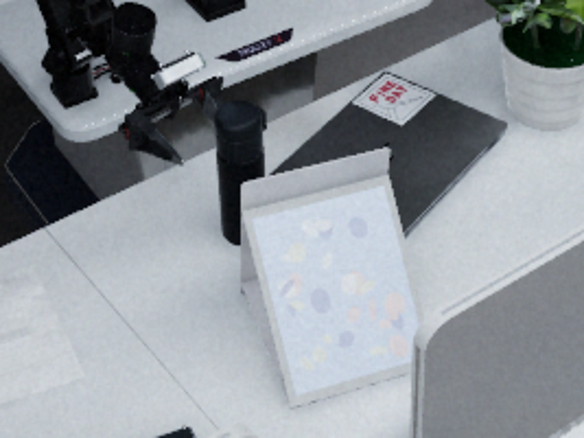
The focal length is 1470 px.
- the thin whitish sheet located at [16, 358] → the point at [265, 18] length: 0.79 meters.
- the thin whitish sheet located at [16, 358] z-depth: 1.91 meters.
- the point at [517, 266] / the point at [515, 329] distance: 0.08 meters.
